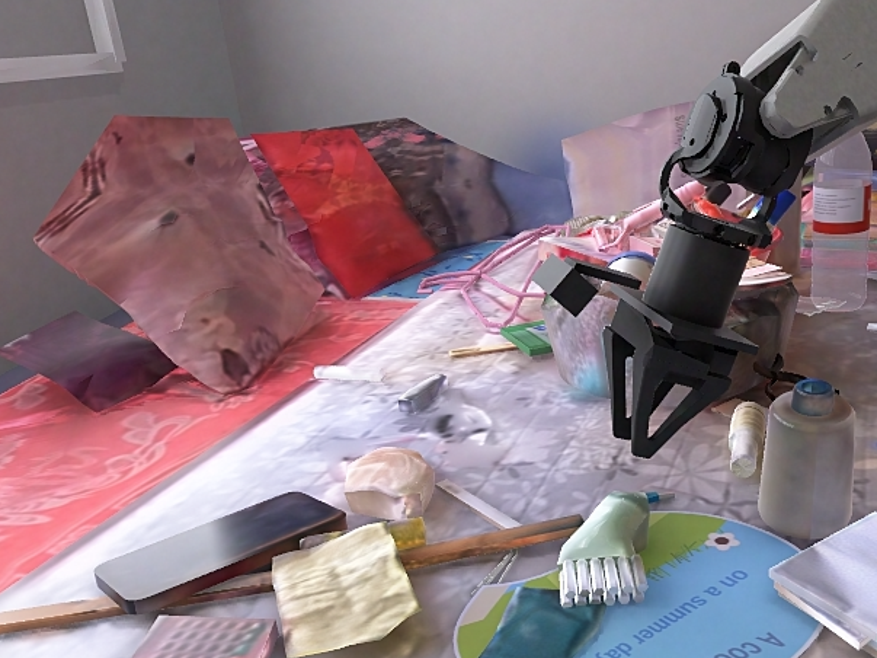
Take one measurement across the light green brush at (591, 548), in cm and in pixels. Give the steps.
Actual size ≈ 5.6 cm
Endpoints: (561, 548), (644, 549)
Apparent size = √((644 − 561)² + (549 − 548)²) = 83 px
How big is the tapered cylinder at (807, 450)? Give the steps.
Actual size ≈ 10.6 cm
Endpoints: (803, 538), (811, 378)
Apparent size = √((811 − 803)² + (538 − 378)²) = 160 px
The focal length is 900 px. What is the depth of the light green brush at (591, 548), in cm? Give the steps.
Depth = focal length × actual size / apparent size = 900 × 5.6 / 83 = 60.7 cm
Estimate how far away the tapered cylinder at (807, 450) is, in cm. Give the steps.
Depth = focal length × actual size / apparent size = 900 × 10.6 / 160 = 59.6 cm
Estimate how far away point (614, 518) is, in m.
0.59
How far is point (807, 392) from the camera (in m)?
0.57
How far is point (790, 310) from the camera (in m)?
0.87
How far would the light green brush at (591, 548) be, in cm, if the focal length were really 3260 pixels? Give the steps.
Depth = focal length × actual size / apparent size = 3260 × 5.6 / 83 = 220.0 cm
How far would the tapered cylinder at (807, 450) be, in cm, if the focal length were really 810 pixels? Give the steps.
Depth = focal length × actual size / apparent size = 810 × 10.6 / 160 = 53.7 cm
